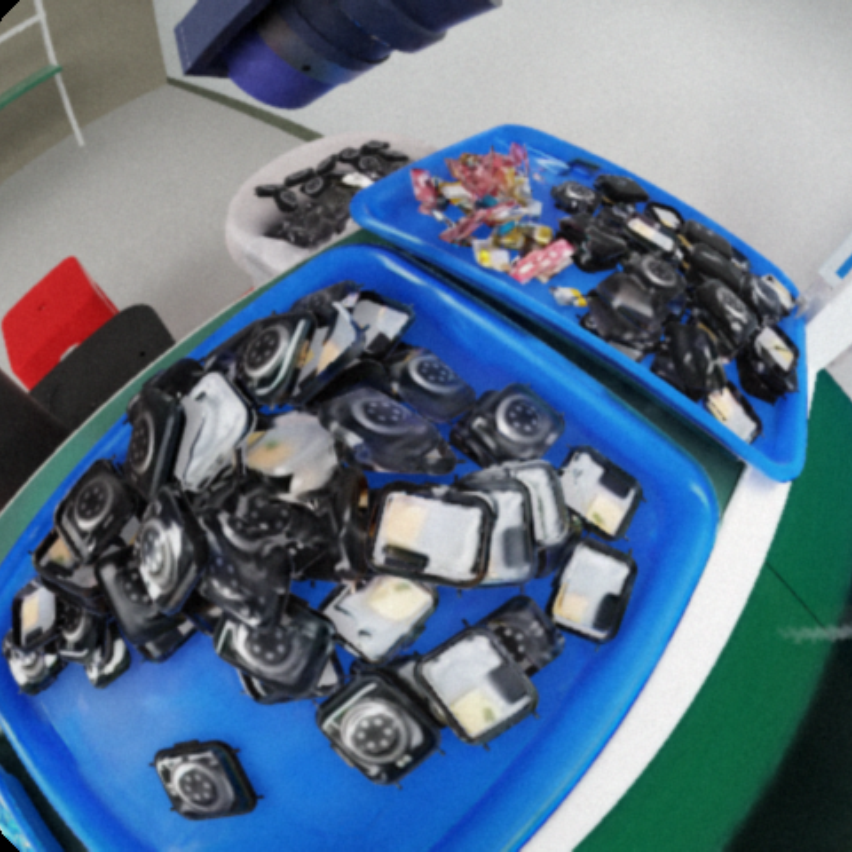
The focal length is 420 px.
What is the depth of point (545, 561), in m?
0.154
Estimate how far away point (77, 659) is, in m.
0.108
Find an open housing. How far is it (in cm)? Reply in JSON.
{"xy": [425, 526], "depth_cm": 14.7}
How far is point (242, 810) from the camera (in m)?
0.101
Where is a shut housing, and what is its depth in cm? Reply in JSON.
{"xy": [268, 355], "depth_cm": 15.4}
